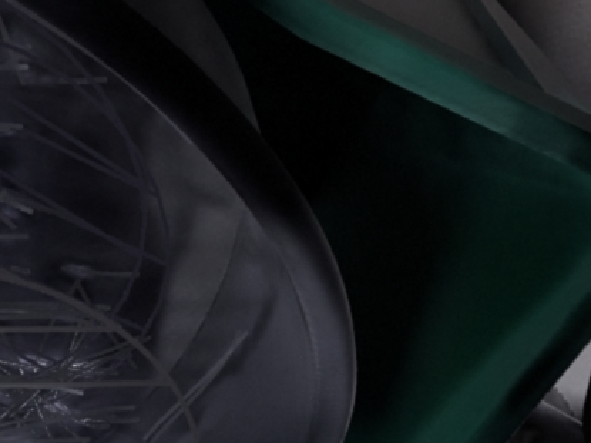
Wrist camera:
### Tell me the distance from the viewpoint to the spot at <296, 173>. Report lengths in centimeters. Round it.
76 centimeters

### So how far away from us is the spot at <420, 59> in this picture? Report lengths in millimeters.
366 millimeters

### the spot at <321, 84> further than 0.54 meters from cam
Yes

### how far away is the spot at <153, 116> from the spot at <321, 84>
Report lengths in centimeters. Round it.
33 centimeters

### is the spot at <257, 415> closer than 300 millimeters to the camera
No

